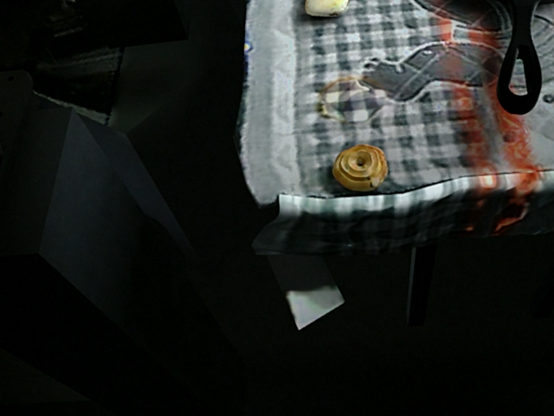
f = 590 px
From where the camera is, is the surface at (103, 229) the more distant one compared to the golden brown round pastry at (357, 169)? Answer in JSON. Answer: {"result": true}
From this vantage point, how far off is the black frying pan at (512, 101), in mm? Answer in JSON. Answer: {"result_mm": 390}
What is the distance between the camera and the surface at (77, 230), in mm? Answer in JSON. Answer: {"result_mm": 492}
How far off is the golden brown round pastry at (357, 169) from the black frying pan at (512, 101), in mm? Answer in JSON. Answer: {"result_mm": 112}
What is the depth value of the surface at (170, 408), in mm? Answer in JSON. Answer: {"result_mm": 837}
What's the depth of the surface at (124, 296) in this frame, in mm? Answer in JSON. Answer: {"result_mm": 577}
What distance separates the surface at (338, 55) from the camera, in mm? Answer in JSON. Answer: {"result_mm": 483}
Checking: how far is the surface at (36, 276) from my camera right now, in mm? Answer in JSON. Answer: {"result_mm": 462}
